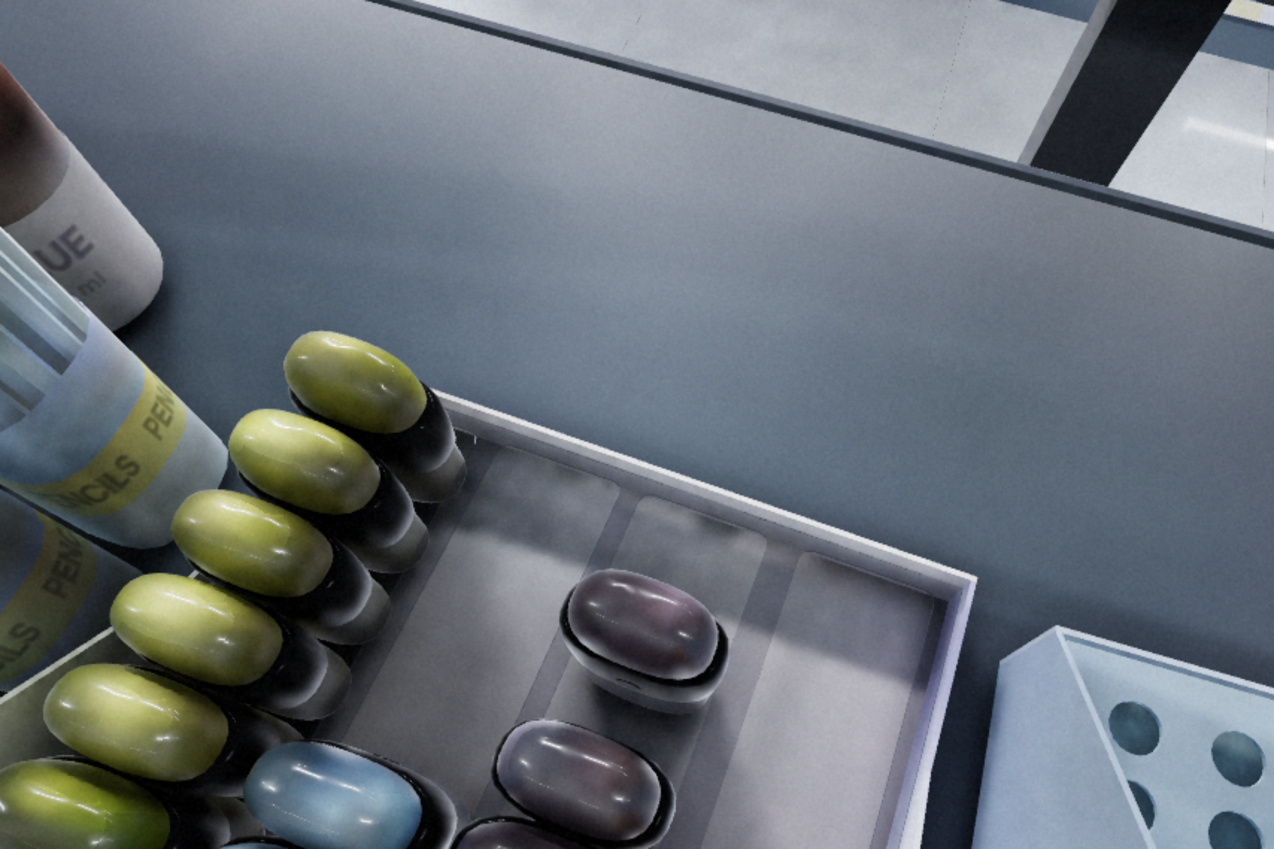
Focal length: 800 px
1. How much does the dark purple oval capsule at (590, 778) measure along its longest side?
around 1.4 inches
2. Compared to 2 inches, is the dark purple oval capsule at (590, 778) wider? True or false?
false
